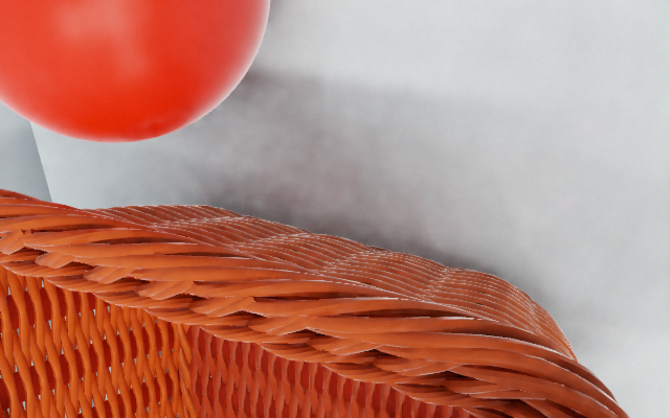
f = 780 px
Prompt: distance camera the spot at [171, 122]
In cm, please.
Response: It's 20.2 cm away.

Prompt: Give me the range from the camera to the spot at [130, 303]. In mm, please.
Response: The depth is 186 mm.

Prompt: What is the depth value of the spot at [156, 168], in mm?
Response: It's about 285 mm away.

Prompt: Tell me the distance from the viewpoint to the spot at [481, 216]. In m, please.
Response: Looks like 0.236 m.

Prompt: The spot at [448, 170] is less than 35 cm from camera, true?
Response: Yes.

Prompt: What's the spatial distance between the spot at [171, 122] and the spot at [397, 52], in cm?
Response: Around 6.8 cm, point to point.

